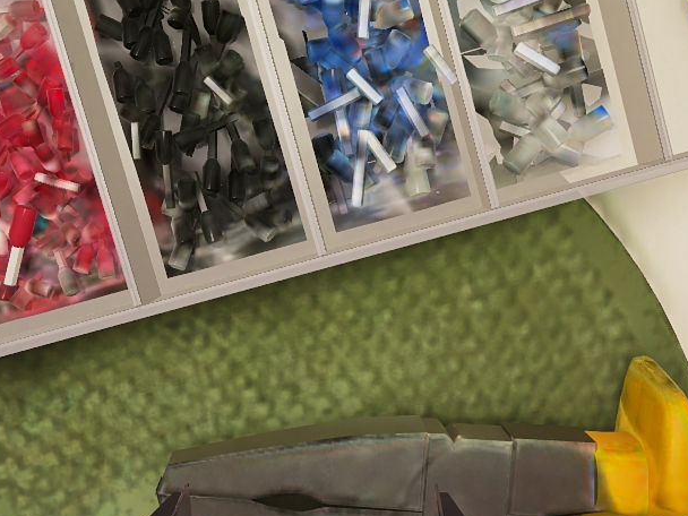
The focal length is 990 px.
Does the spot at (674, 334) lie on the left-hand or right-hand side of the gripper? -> Right!
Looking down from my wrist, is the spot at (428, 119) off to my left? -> no
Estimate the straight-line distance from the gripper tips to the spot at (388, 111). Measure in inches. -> Estimated at 3.3 in.
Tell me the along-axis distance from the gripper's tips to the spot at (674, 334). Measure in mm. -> Looks like 73 mm.
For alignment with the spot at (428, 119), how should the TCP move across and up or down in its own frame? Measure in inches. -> You'd move 0.8 in to the right and 1.4 in up.
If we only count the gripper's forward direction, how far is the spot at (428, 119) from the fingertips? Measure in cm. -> 7.2 cm or so.
